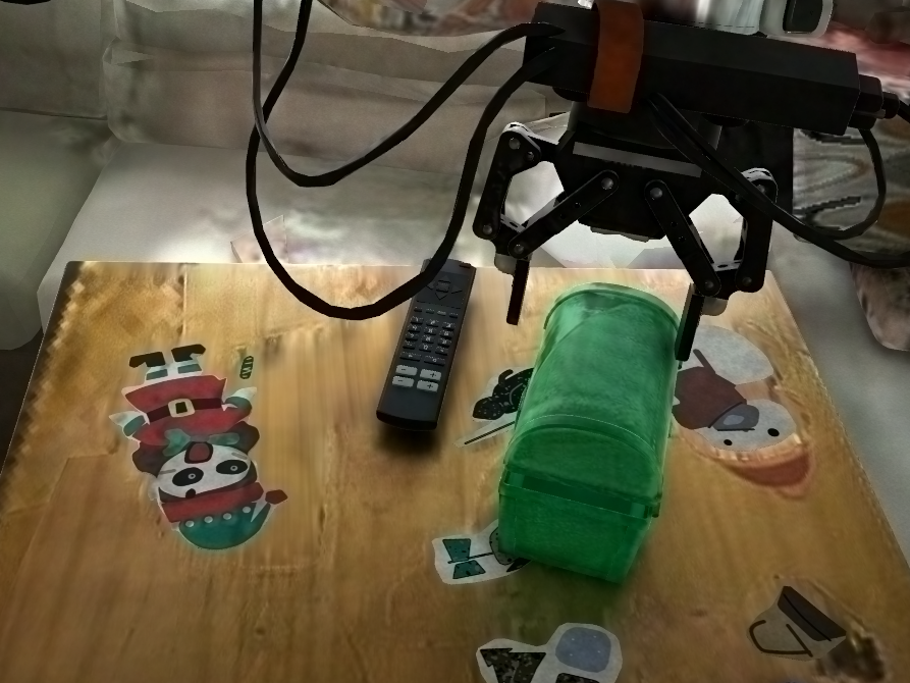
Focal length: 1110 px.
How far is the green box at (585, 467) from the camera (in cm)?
60.7
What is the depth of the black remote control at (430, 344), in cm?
69.6
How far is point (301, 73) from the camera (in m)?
1.75
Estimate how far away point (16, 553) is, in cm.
57.8
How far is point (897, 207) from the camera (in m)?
1.41
